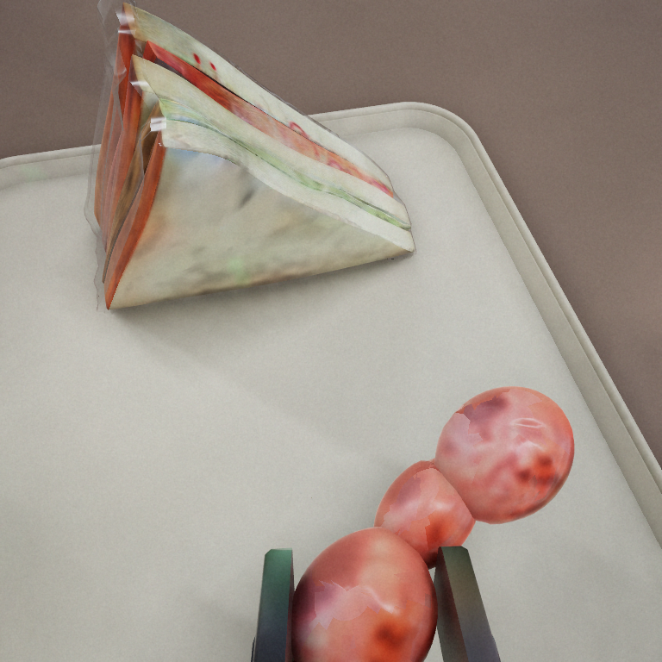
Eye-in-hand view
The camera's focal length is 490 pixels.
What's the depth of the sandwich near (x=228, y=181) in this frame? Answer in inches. 5.8 inches
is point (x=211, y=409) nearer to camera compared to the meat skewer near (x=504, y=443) no
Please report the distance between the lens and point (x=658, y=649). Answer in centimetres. 17.3 centimetres
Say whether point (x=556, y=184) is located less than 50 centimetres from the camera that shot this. yes
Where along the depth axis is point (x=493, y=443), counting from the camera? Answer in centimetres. 12.3 centimetres
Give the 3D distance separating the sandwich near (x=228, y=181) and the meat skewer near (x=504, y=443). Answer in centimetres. 10.8 centimetres
